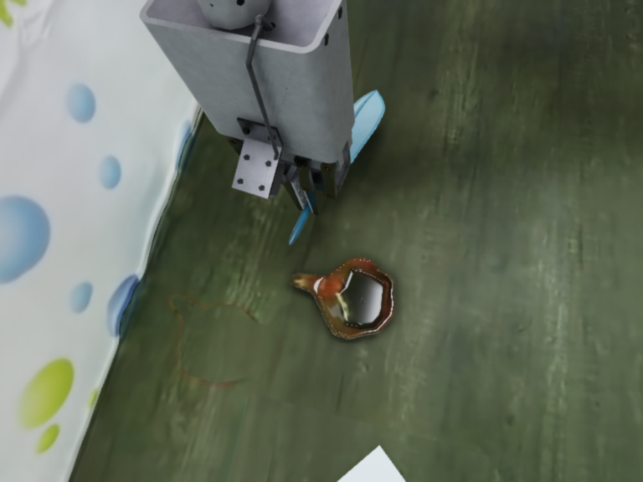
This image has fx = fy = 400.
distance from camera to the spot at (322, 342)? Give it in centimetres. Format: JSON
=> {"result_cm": 39.6}
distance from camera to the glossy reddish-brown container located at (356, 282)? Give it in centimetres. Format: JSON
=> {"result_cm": 39.7}
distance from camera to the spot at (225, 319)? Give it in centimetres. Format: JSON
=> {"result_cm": 41.8}
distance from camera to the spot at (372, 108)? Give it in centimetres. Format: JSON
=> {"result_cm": 42.1}
